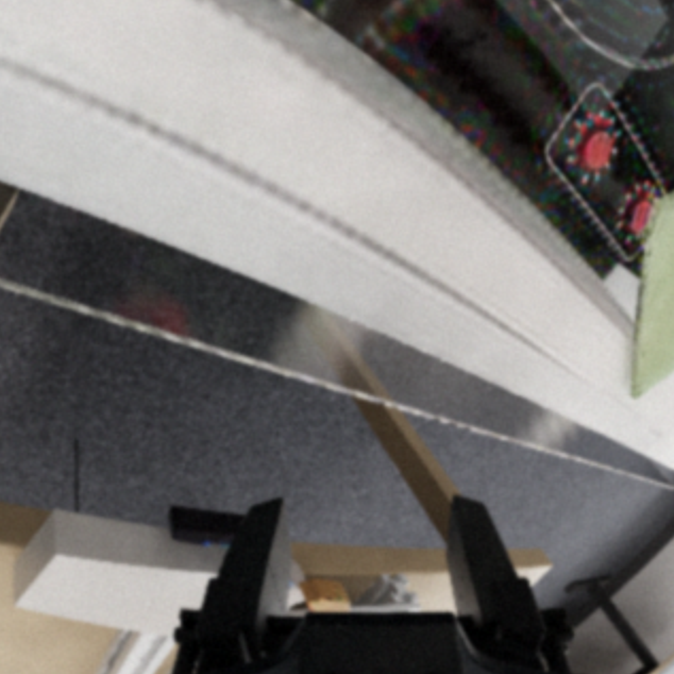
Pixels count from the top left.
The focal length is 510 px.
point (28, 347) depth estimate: 24.6in.
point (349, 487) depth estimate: 41.9in.
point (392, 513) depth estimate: 46.8in.
